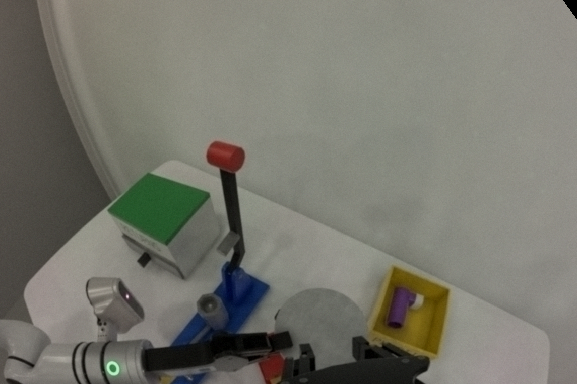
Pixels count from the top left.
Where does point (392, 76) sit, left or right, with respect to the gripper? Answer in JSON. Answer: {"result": "right"}
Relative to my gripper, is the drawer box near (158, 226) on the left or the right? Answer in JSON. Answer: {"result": "left"}
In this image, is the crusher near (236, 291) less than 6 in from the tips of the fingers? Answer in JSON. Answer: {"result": false}
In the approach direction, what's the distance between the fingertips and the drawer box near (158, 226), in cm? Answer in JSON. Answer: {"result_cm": 18.4}
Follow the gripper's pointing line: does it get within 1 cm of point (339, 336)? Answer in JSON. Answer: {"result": false}
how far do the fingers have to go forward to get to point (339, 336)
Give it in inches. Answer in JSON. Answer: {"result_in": 2.5}
